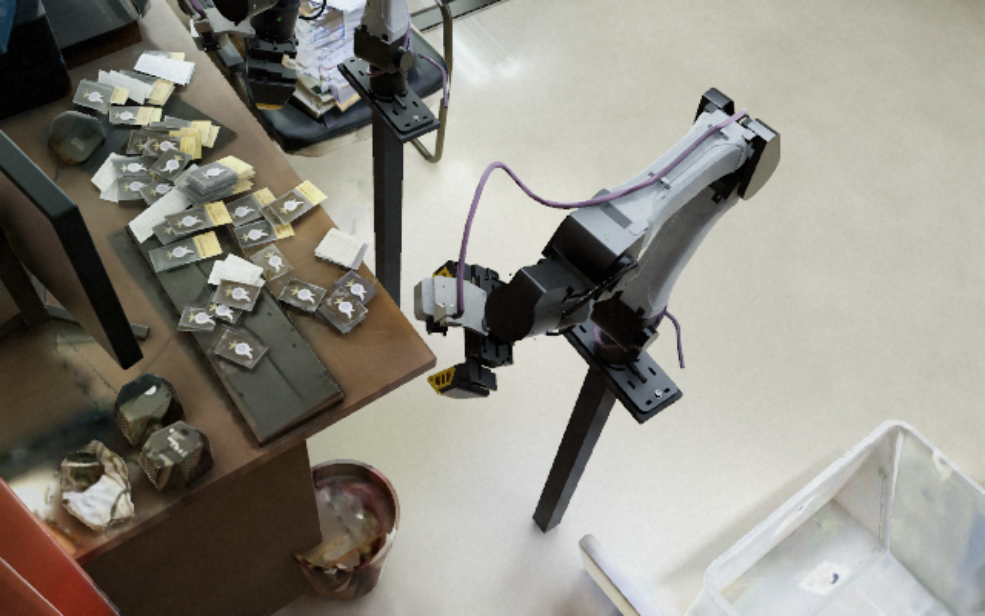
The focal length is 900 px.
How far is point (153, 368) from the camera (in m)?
1.226
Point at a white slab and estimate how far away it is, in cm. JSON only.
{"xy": [627, 599], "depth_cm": 148.3}
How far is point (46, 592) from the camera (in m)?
0.820
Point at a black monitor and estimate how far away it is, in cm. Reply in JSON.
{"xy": [45, 224], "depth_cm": 90.8}
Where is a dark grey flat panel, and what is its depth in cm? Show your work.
Position in the image: (287, 379)
Edges: (226, 392), (306, 341)
Size in the image = √((306 - 226)² + (392 - 341)²) = 95 px
Physical size ≈ 12.8 cm
Distance = focal length · physical size / size in the image = 900 · 12.8 / 95 = 121.3 cm
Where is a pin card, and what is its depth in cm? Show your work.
Position in the image: (179, 225)
Edges: (169, 225), (227, 211)
Size in the image = √((227 - 169)² + (225 - 211)²) = 60 px
Physical size ≈ 8.6 cm
Distance = focal length · physical size / size in the image = 900 · 8.6 / 60 = 129.0 cm
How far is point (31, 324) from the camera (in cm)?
121.4
